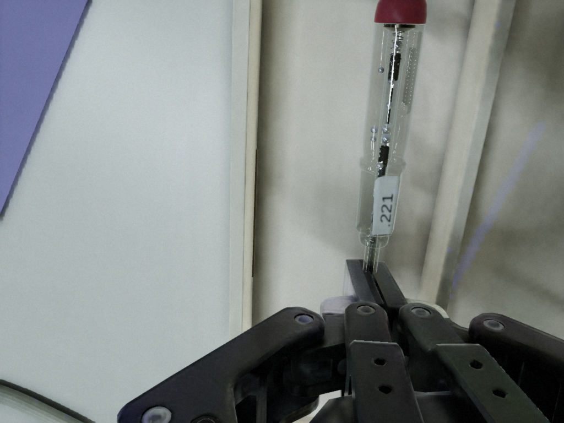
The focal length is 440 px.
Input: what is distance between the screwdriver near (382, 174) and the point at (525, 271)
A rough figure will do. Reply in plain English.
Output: Around 12 cm.
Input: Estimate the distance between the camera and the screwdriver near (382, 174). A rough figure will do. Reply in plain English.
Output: Roughly 14 cm from the viewpoint.
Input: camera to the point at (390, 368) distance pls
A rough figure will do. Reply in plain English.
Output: About 9 cm from the camera.
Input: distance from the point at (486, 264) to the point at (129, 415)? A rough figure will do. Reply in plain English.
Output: Somewhere around 18 cm.
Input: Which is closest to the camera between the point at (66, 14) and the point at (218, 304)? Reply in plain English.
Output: The point at (66, 14) is nearer the lens.
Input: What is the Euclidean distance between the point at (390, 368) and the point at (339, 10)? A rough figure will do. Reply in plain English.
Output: It's about 13 cm.
